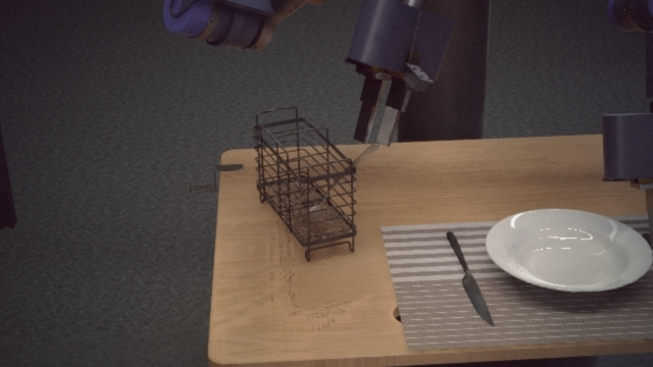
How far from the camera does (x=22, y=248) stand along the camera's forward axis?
2.684 meters

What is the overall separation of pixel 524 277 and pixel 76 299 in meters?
1.464

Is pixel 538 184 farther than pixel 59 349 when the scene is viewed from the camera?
No

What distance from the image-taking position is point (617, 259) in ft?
4.402

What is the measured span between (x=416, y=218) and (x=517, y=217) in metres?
0.154

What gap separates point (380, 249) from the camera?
1.416 meters

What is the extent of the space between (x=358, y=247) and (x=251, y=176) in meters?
0.279

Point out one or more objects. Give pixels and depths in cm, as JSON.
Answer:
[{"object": "white plate", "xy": [563, 236], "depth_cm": 140.2}, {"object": "black wire utensil basket", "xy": [353, 232], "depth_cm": 138.8}]

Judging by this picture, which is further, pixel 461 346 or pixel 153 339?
pixel 153 339

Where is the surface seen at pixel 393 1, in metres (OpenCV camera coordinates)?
(0.080, -0.219, 1.240)

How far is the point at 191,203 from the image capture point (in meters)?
2.894

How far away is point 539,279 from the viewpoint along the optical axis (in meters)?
1.280

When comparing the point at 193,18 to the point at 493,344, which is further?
the point at 193,18

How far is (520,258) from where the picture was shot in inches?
53.54

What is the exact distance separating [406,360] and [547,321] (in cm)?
18.4

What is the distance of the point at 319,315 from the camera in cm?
127.3

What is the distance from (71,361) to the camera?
7.342ft

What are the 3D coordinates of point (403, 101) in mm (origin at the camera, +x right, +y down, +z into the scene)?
(99, -106, 1331)
